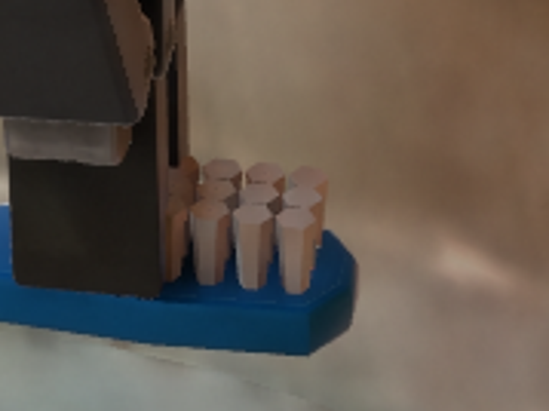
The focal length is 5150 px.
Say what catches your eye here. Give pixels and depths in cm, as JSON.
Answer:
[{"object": "blue brush", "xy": [286, 295], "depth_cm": 74.8}]

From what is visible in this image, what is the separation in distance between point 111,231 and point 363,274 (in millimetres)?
85

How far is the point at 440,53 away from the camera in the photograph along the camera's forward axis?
80.6cm

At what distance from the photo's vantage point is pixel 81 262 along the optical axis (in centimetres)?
74.6

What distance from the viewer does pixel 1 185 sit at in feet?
2.742

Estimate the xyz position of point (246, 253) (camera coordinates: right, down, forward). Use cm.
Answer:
(-0.4, 0.7, 74.6)

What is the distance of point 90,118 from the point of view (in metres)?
0.701

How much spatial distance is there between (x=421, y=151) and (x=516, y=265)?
24 mm

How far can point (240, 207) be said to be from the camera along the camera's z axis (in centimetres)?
74.6

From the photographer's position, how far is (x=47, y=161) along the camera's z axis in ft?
2.418

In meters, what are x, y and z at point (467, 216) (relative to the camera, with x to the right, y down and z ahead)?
(0.030, 0.002, 0.805)

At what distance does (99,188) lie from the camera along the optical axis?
73.8 cm

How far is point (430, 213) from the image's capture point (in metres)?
0.809
